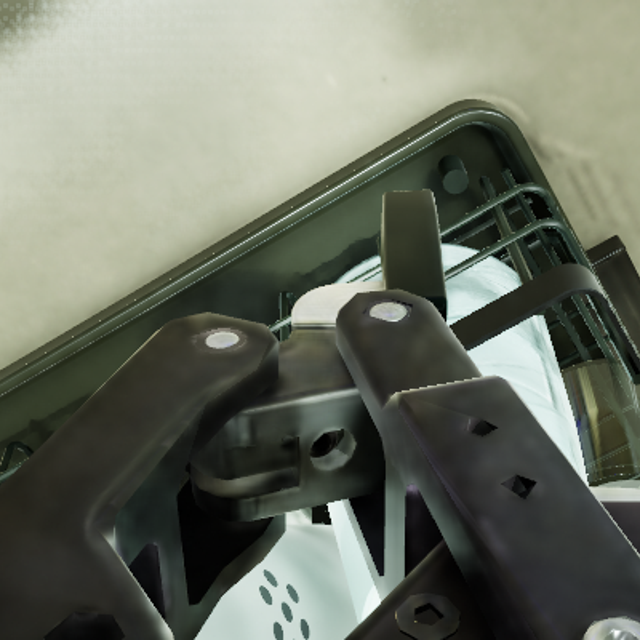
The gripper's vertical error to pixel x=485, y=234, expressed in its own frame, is 9.3 cm down.
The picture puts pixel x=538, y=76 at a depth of 37.4 cm.
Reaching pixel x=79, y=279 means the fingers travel 13.8 cm left, 10.7 cm down and 20.0 cm forward.
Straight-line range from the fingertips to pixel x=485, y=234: 22.7 cm.
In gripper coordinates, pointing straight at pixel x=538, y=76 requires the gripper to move down.
